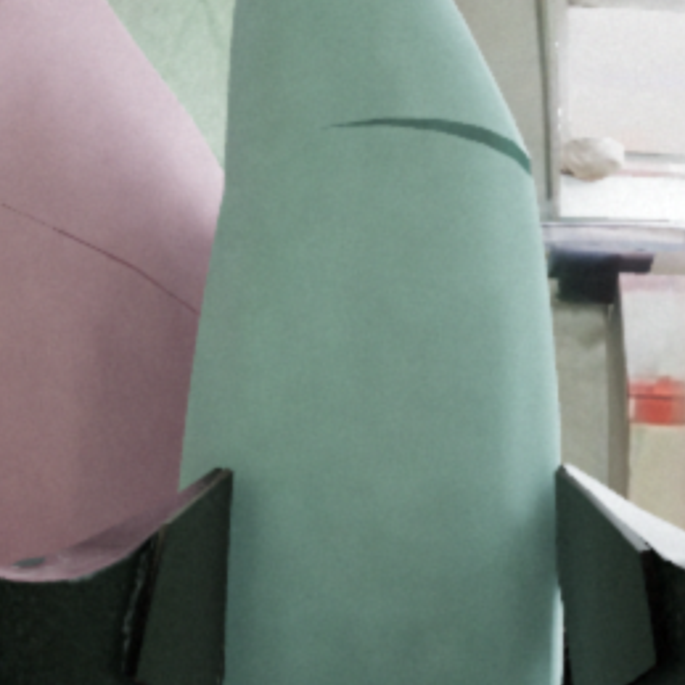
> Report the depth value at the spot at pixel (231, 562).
125 millimeters
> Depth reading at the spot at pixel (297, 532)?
122 millimeters
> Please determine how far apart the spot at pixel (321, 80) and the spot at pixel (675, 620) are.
175 millimeters
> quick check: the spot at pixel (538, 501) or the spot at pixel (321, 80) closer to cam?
the spot at pixel (538, 501)
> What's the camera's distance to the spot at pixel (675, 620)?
69 millimeters
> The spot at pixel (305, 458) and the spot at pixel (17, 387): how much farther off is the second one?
67 millimeters
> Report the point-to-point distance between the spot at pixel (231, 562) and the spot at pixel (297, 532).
19 millimeters
